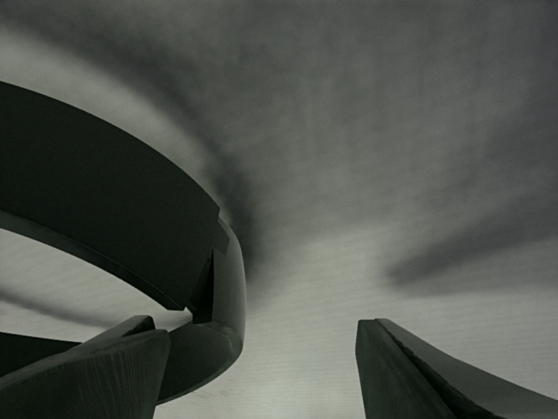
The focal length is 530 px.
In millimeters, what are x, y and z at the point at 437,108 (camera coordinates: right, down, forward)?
(27, -17, 92)

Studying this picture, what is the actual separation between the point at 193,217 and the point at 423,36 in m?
0.053

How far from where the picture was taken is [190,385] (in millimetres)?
176

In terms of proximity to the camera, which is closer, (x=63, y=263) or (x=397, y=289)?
(x=397, y=289)

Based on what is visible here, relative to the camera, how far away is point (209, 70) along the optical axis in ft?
0.310

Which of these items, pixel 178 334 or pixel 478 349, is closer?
pixel 478 349

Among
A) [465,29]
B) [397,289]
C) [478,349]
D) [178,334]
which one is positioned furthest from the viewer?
[178,334]

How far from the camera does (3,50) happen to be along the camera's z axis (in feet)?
0.329

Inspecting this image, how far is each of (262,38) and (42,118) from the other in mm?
39

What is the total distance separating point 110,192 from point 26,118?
0.057ft

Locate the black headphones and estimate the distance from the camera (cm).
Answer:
(154, 207), 9.7 cm

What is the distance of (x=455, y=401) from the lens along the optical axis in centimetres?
8.1

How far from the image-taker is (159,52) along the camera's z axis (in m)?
0.093

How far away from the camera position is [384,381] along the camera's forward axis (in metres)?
0.111

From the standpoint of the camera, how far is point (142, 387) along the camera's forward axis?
0.397ft

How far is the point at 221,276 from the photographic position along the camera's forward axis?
0.113 meters

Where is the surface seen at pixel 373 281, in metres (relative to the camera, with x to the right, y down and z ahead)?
(0.026, 0.020, 0.146)

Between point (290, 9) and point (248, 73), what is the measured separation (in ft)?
0.051
